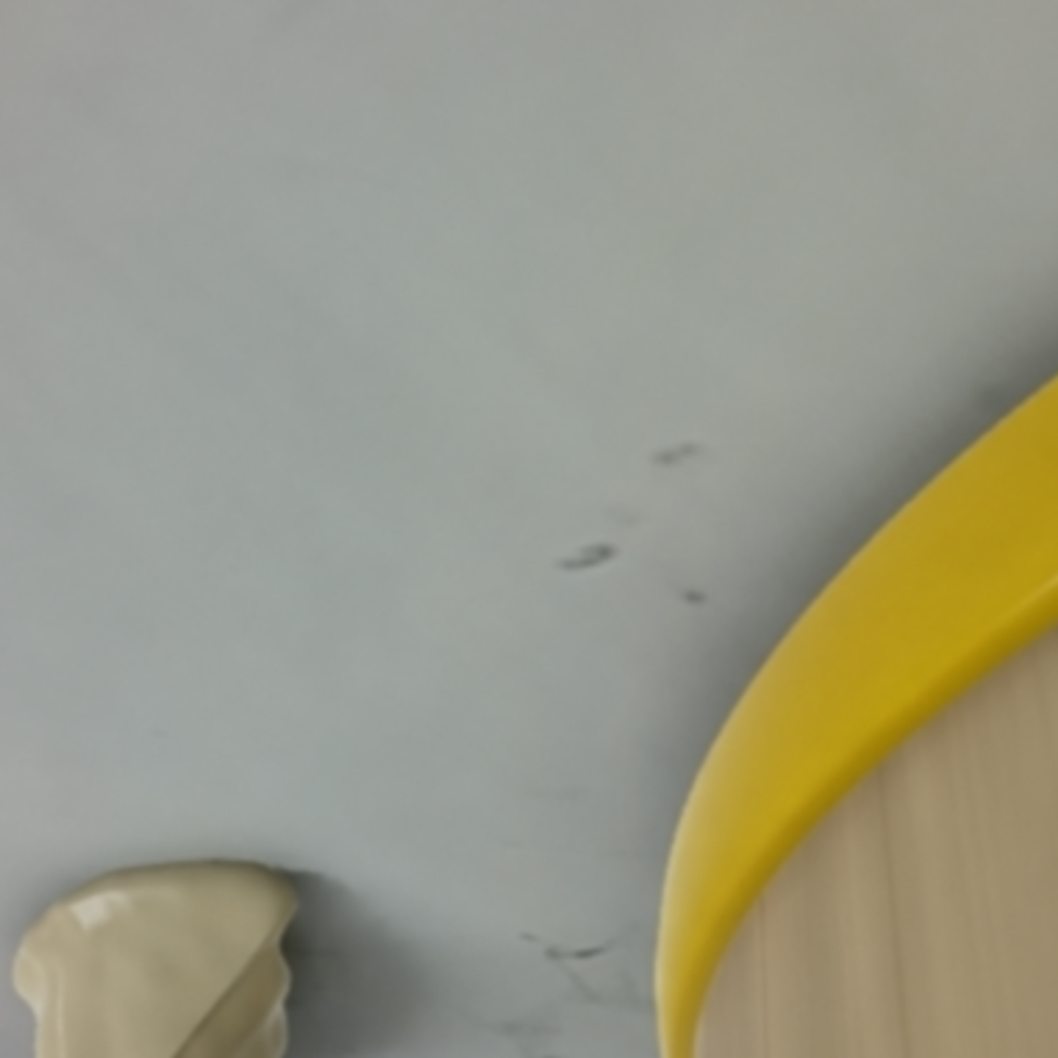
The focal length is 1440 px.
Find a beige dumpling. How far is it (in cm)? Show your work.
Position in the image: (201, 956)
Edges: (39, 1024), (285, 1044)
Size in the image = √((285 - 39)² + (1044 - 1024)²) = 247 px
Real size ≈ 2.6 cm
Depth = focal length · real size / size in the image = 1440 · 2.6 / 247 = 15.2 cm
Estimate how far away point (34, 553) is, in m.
0.114
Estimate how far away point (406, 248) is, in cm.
9.0
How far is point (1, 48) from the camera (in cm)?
8.0
